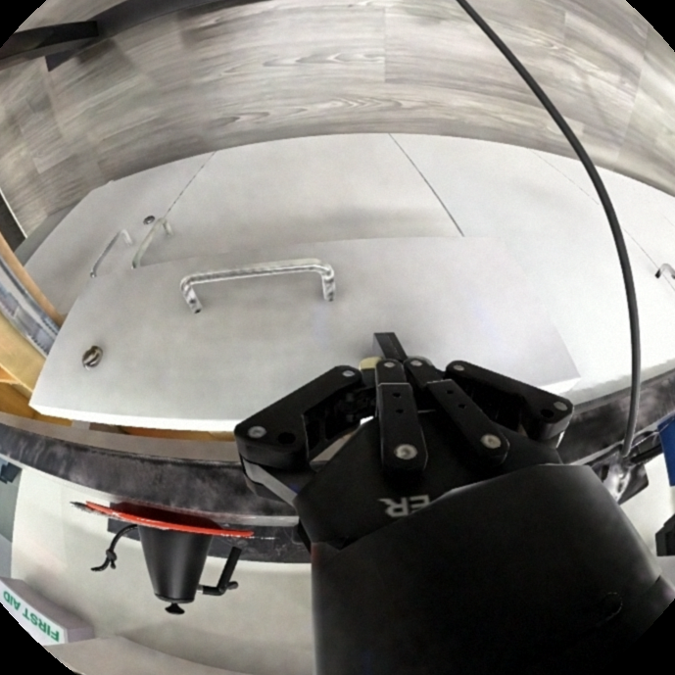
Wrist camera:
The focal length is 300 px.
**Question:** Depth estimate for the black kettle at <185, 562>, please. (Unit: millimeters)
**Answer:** I'd say 353mm.

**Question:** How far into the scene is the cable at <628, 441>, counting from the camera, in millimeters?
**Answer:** 149mm or so.

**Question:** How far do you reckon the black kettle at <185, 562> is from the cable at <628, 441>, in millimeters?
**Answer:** It comes to 596mm.

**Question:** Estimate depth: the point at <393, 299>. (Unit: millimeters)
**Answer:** That's 208mm.

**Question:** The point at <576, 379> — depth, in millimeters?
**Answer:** It's about 159mm away.

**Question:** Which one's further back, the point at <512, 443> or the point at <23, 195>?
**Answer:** The farther one is the point at <23, 195>.

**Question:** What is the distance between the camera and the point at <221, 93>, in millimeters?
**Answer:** About 566mm from the camera.

